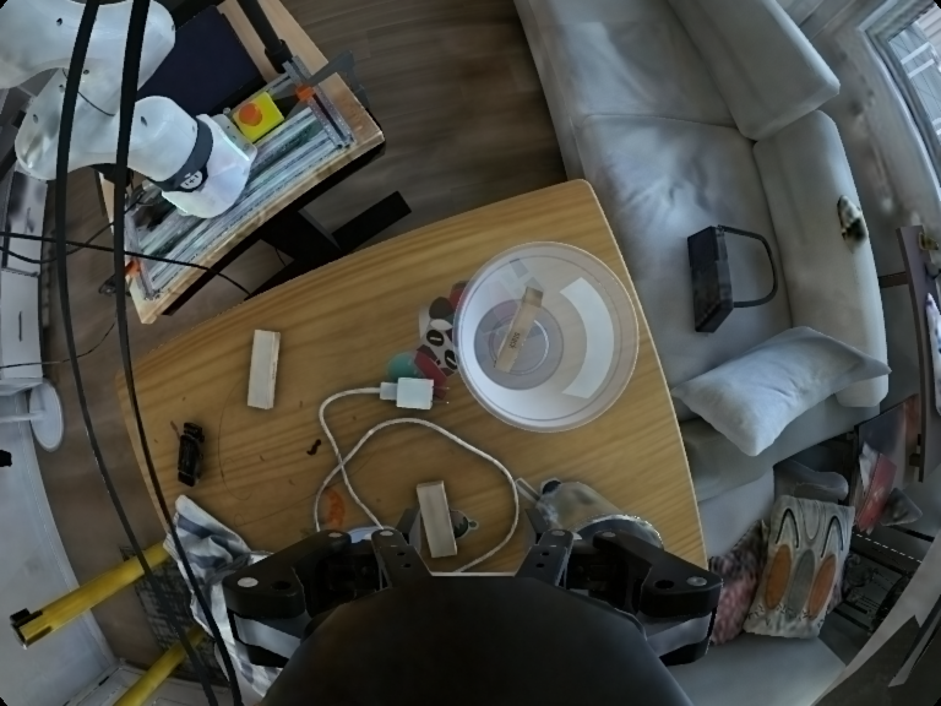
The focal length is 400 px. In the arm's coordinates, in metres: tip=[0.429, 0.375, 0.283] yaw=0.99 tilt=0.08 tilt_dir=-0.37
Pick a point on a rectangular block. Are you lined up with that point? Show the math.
Rectangular block: at (430, 498)
Going straight down, the gripper lands at: (468, 447)
Offset right in the picture ≈ -0.035 m
Offset up in the picture ≈ -0.047 m
Picture right, in the arm's axes = (cos(yaw), sin(yaw)) = (cos(0.99), sin(0.99)) = (0.549, 0.836)
Picture up, in the arm's axes = (-sin(yaw), cos(yaw)) = (-0.836, 0.549)
Move = offset right × picture right + offset up × picture up = -0.035 × (0.549, 0.836) + (-0.047) × (-0.836, 0.549) = (0.020, -0.055) m
New position = tip + move = (0.429, 0.375) + (0.020, -0.055) = (0.449, 0.320) m
Distance to move = √(0.020² + (-0.055)²) = 0.059 m
Lined up (within 0.02 m)? 0.059 ≥ 0.02, so no
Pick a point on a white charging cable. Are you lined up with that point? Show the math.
White charging cable: at (385, 387)
Going straight down, the gripper lands at: (468, 447)
Offset right in the picture ≈ -0.074 m
Offset up in the picture ≈ 0.057 m
Picture right, in the arm's axes = (cos(yaw), sin(yaw)) = (cos(0.99), sin(0.99)) = (0.549, 0.836)
Picture up, in the arm's axes = (-sin(yaw), cos(yaw)) = (-0.836, 0.549)
Move = offset right × picture right + offset up × picture up = -0.074 × (0.549, 0.836) + 0.057 × (-0.836, 0.549) = (-0.088, -0.031) m
New position = tip + move = (0.429, 0.375) + (-0.088, -0.031) = (0.341, 0.344) m
Distance to move = √((-0.088)² + (-0.031)²) = 0.093 m
Lined up (within 0.02 m)? 0.093 ≥ 0.02, so no
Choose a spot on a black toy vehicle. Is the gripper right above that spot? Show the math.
Black toy vehicle: at (191, 439)
Going straight down, the gripper lands at: (468, 447)
Offset right in the picture ≈ -0.294 m
Offset up in the picture ≈ -0.004 m
Picture right, in the arm's axes = (cos(yaw), sin(yaw)) = (cos(0.99), sin(0.99)) = (0.549, 0.836)
Picture up, in the arm's axes = (-sin(yaw), cos(yaw)) = (-0.836, 0.549)
Move = offset right × picture right + offset up × picture up = -0.294 × (0.549, 0.836) + (-0.004) × (-0.836, 0.549) = (-0.158, -0.248) m
New position = tip + move = (0.429, 0.375) + (-0.158, -0.248) = (0.271, 0.127) m
Distance to move = √((-0.158)² + (-0.248)²) = 0.294 m
Lined up (within 0.02 m)? 0.294 ≥ 0.02, so no
